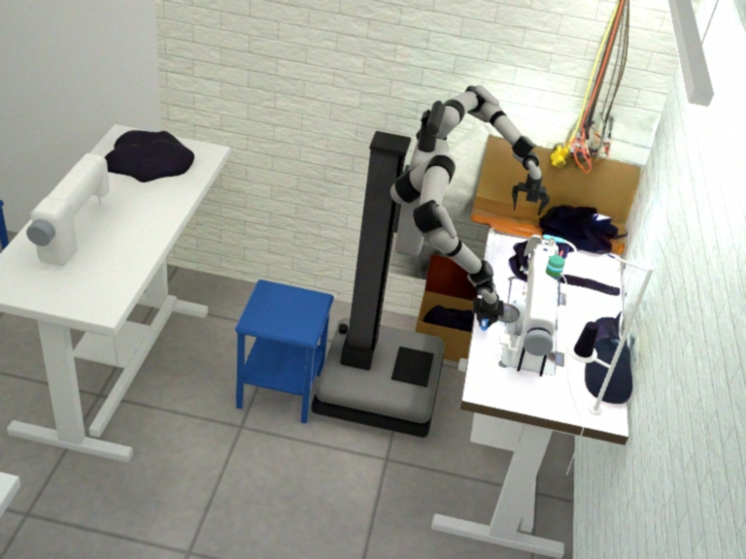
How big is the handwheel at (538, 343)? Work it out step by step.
True size: about 10.1 cm
Endpoints: (538, 324), (538, 356)
Apparent size = 356 - 324 = 32 px
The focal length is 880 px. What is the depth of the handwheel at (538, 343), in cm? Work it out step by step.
Depth = focal length * true size / apparent size = 880 * 10.1 / 32 = 277.8 cm
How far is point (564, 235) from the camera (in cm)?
345.6
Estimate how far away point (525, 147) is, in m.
3.129
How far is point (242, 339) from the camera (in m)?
3.367
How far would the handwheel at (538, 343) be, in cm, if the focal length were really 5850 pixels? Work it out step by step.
Depth = focal length * true size / apparent size = 5850 * 10.1 / 32 = 1846.4 cm
